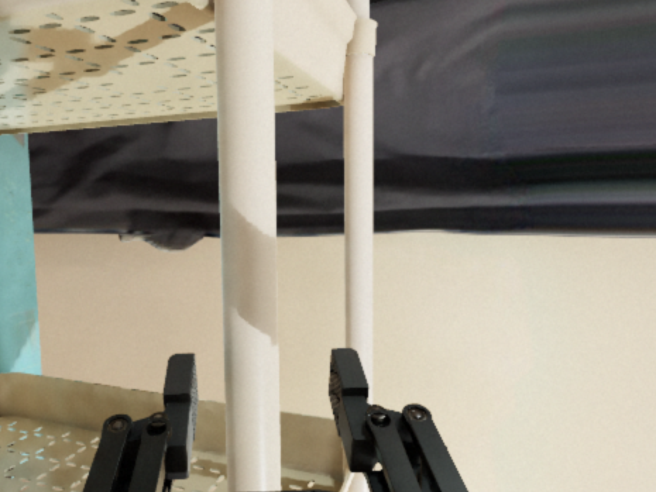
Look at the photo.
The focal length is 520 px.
farther object (the surface at 143,425 | the surface at 452,47):
The surface at 452,47
farther object (the surface at 511,230 | the surface at 226,145):
The surface at 511,230
farther object (the surface at 270,408 | the surface at 364,258):
The surface at 364,258
the surface at 511,230–the surface at 364,258 distance:
49.8cm
